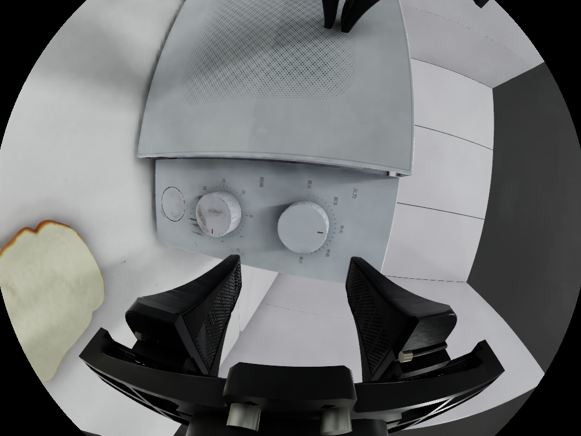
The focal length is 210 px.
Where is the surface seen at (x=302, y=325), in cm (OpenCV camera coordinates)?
(4.1, 36.0, 62.4)

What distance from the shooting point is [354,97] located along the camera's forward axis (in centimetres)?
11.6

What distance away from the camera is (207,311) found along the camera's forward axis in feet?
0.233

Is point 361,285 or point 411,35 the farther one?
point 411,35

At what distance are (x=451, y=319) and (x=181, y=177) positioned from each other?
22.5cm

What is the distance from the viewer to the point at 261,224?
175mm

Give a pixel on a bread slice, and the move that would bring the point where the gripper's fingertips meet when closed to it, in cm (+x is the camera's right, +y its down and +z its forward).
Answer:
(65,255), offset (-18.1, -0.2, -3.2)

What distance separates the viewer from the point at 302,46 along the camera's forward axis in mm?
117

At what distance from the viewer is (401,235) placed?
3.177 feet

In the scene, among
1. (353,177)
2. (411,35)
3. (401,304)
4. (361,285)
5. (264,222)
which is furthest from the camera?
(411,35)

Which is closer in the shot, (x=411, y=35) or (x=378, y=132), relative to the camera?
(x=378, y=132)

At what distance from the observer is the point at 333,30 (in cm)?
10.9

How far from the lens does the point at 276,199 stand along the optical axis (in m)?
0.167

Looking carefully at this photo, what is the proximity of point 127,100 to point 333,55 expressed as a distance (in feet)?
0.652

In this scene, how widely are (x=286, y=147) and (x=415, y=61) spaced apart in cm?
119.7

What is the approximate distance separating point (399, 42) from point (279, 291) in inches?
33.65

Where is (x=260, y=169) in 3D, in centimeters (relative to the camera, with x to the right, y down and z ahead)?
(-2.4, -4.0, 16.5)

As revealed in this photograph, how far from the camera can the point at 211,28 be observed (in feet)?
0.419
